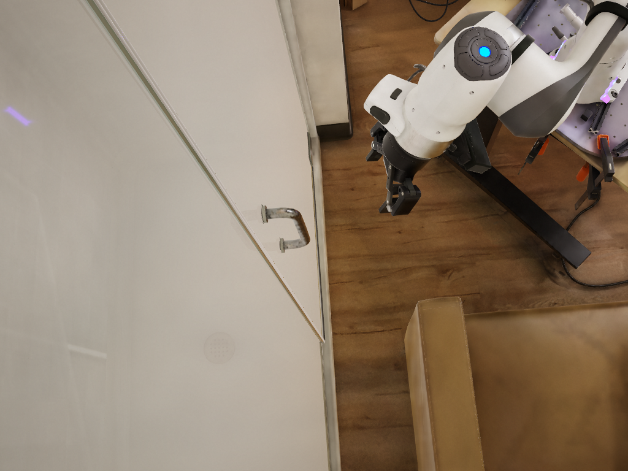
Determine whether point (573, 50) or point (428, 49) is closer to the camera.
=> Point (573, 50)
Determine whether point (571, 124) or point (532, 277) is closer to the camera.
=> Point (571, 124)
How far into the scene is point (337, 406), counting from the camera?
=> 2.10 metres
